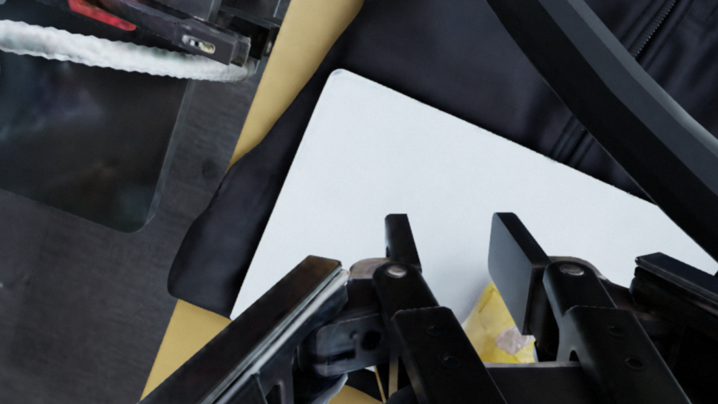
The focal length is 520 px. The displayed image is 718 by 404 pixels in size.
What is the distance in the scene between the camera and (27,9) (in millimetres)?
320

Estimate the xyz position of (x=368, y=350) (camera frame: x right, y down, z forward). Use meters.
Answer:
(0.002, 0.035, 0.124)

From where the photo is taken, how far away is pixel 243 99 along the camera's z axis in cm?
108.0

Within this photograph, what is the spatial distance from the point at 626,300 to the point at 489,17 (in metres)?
0.22

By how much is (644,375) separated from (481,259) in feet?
0.92

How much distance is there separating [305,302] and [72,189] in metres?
0.33

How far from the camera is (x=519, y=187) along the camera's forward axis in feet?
1.12

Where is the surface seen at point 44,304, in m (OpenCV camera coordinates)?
(-0.773, 0.253, 1.265)

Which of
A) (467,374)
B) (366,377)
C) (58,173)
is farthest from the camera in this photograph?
(366,377)

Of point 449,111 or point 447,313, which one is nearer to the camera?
point 447,313

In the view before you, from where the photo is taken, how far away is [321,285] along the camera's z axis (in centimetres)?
11.2

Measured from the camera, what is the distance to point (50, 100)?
341mm

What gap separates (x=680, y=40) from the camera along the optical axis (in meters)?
0.31

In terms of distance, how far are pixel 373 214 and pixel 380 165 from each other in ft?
0.11

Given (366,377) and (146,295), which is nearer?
(366,377)

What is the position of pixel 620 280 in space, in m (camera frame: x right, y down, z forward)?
(0.183, 0.055, 0.369)

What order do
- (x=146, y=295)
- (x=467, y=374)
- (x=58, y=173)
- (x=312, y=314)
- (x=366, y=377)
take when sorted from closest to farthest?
(x=467, y=374) → (x=312, y=314) → (x=58, y=173) → (x=366, y=377) → (x=146, y=295)

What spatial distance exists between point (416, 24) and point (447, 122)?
0.211 feet

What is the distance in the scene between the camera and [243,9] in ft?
3.19

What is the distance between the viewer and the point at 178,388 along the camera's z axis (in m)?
0.08

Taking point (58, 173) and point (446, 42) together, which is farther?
point (58, 173)

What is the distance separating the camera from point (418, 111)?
1.057 feet

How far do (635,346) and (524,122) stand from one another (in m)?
0.27
